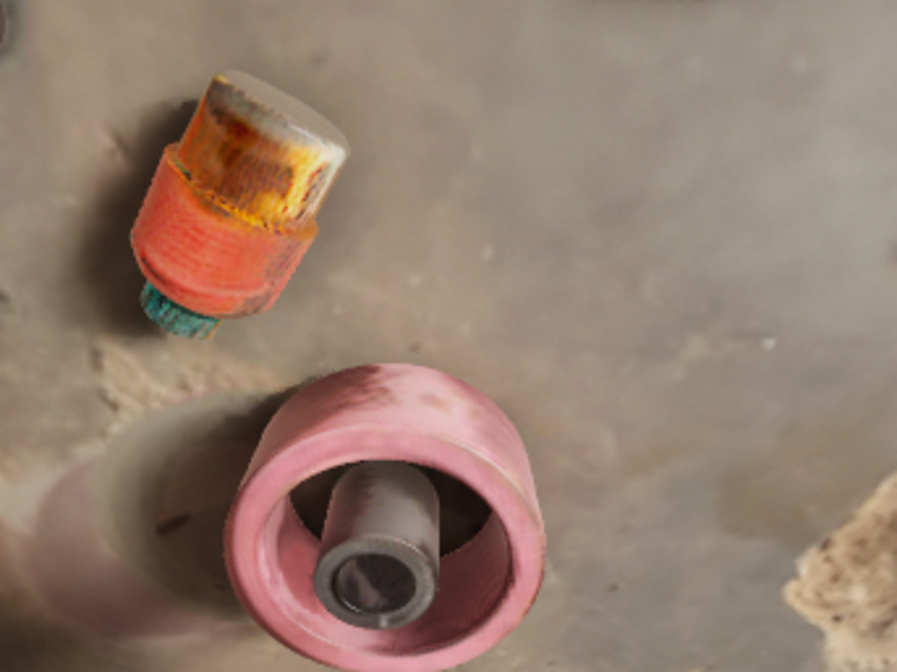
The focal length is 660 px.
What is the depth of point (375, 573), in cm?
16.0
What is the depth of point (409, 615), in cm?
14.8
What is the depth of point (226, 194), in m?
0.112
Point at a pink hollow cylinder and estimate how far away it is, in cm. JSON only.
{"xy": [487, 563], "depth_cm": 16.1}
